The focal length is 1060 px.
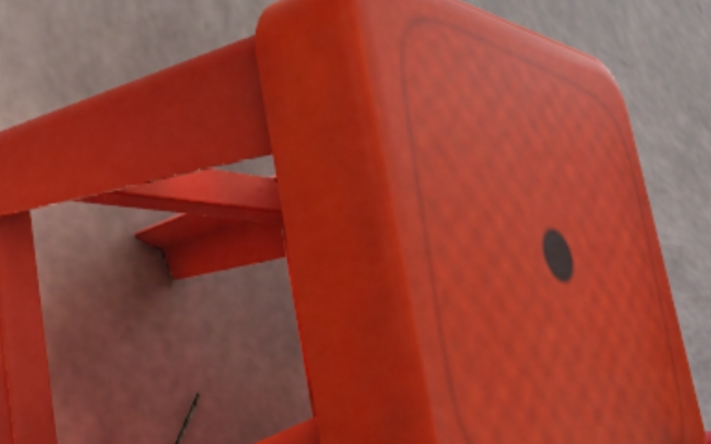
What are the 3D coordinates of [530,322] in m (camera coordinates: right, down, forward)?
(0.077, 0.044, 0.461)

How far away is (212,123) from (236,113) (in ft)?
0.048

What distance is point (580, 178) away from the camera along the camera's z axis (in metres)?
0.539

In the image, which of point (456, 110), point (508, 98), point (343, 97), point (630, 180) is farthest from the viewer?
point (630, 180)

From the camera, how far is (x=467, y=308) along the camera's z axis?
0.428 m

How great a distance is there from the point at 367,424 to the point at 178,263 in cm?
52.0

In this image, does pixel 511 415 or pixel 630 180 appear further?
pixel 630 180

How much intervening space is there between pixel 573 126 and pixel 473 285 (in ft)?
0.498

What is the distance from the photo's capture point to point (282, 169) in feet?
1.444

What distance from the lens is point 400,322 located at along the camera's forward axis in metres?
0.399

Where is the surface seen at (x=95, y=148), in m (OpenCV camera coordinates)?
(-0.126, -0.035, 0.528)

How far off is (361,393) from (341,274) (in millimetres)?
47

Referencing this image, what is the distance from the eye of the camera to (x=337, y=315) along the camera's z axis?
0.416m

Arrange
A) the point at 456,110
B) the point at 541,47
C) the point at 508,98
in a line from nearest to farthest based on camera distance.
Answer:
the point at 456,110 < the point at 508,98 < the point at 541,47

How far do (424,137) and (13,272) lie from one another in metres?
0.255

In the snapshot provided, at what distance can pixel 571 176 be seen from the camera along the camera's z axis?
53.2cm

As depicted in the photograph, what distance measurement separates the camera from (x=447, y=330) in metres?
0.413

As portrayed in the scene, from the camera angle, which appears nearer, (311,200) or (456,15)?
(311,200)

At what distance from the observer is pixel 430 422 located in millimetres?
390

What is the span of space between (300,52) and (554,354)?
6.78 inches

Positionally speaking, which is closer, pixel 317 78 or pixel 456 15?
pixel 317 78

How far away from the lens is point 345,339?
0.412m

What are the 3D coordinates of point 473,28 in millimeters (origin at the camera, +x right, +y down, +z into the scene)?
(55, -91, 500)
